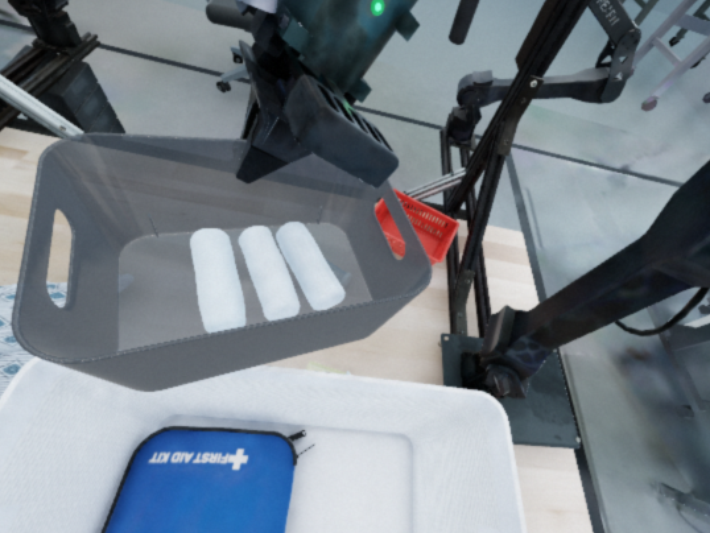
**Question:** Does the white bandage roll located at <325, 293> fall at a range of less than 18 cm from the camera?
**Answer:** no

**Question:** From the white bandage roll located at <325, 293>, how far is the spot at pixel <305, 123>? Measure in centimetres. Reply in plain English.
**Answer:** The distance from the white bandage roll located at <325, 293> to the spot at pixel <305, 123> is 12.4 cm.

**Question:** What's the depth to the spot at pixel <495, 147>? Measure in centimetres. Reply in plain English.
**Answer:** The distance from the camera to the spot at pixel <495, 147> is 48.7 cm.

**Question:** Report the point-to-point distance between the spot at pixel <326, 120> and the spot at pixel <495, 147>. Measure in centimetres. Reply in plain English.
**Answer:** Measured in 3D, the distance from the spot at pixel <326, 120> to the spot at pixel <495, 147> is 44.5 cm.

